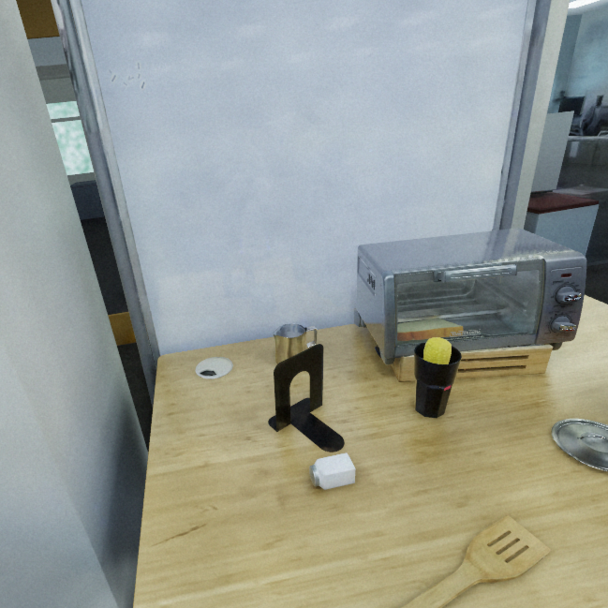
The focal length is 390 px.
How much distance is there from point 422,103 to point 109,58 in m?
0.713

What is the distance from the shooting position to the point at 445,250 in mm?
883

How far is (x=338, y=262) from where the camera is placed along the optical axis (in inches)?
42.16

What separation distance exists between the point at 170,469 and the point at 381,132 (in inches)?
34.75

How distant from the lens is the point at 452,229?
1145mm

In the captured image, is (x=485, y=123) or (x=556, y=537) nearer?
(x=556, y=537)

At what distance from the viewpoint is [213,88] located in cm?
82.1

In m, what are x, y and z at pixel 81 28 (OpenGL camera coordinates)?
(-0.434, 0.534, -0.703)

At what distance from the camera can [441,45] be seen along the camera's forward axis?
953mm

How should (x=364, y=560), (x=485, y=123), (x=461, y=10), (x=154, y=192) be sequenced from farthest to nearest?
1. (x=485, y=123)
2. (x=461, y=10)
3. (x=154, y=192)
4. (x=364, y=560)

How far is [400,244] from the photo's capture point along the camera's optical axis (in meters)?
0.934

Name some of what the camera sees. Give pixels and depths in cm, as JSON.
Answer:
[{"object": "small white container", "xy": [343, 472], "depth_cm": 61.3}, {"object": "black bookend", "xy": [285, 374], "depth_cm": 68.9}, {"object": "wooden slotted stand", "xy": [533, 353], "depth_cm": 87.0}, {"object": "grey toaster oven", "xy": [407, 308], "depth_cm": 80.2}, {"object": "pot lid", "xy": [606, 452], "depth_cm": 68.9}, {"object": "black cup", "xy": [427, 379], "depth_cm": 72.8}]

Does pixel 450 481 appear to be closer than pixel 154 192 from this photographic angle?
Yes

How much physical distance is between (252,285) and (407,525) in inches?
25.17

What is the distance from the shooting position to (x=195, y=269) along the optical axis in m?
0.948

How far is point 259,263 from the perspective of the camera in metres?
0.998

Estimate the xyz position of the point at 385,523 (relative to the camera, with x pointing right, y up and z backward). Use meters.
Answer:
(0.111, -0.317, -0.573)

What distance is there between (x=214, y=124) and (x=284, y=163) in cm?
18.4
